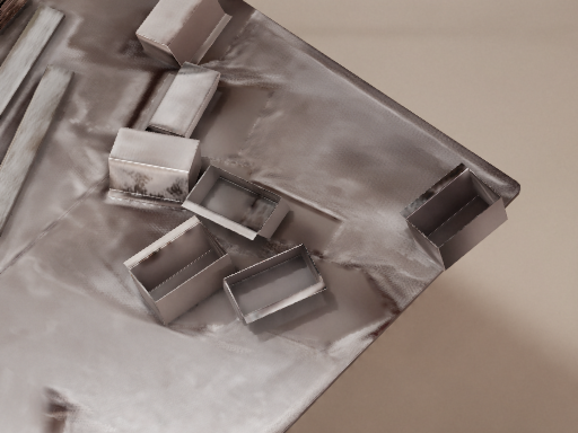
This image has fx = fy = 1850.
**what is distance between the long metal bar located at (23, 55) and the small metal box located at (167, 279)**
roughly 1.2 ft

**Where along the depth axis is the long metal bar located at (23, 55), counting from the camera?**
roughly 7.5 ft

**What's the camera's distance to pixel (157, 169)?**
roughly 7.0 ft

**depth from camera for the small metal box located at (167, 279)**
roughly 6.9 ft

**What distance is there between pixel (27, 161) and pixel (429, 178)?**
roughly 1.6 ft

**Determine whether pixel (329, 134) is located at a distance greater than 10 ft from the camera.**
no

